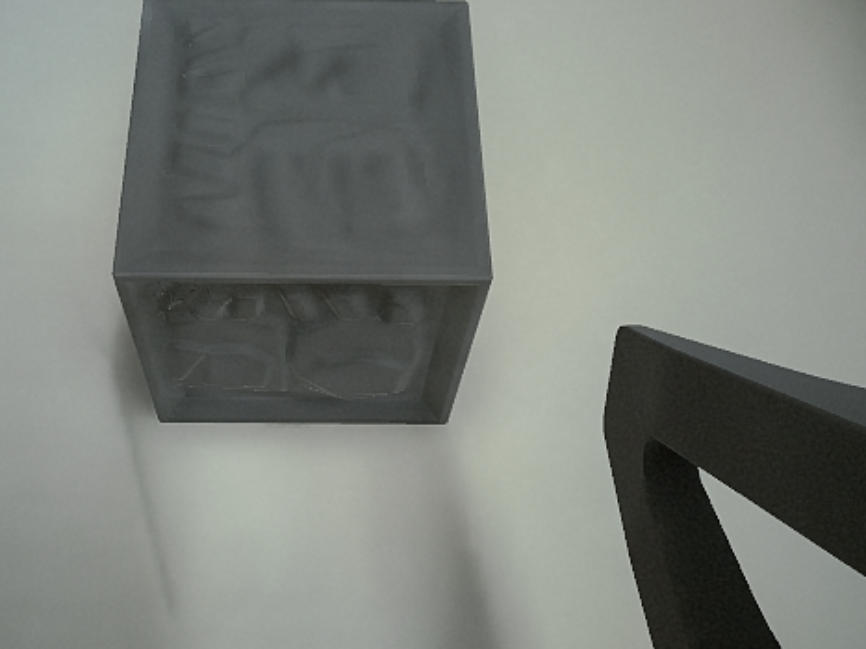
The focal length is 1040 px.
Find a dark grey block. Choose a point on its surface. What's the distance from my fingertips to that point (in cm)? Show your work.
Where the fingertips would meet: pixel (267, 374), depth ~ 12.1 cm
Dark grey block: pixel (366, 134), depth ~ 15.8 cm
Ahead = object depth - fingertip depth = 15.8 - 12.1 = 3.7 cm
Right of the fingertips ~ 1.3 cm
Down from the fingertips ~ -3.4 cm
Total distance = sqrt(ahead**2 + right**2 + down**2) = sqrt(3.7**2 + 1.3**2 + (-3.4)**2) = 5.2 cm
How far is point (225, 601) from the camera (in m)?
0.176
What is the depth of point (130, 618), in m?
0.175
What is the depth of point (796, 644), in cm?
17.5
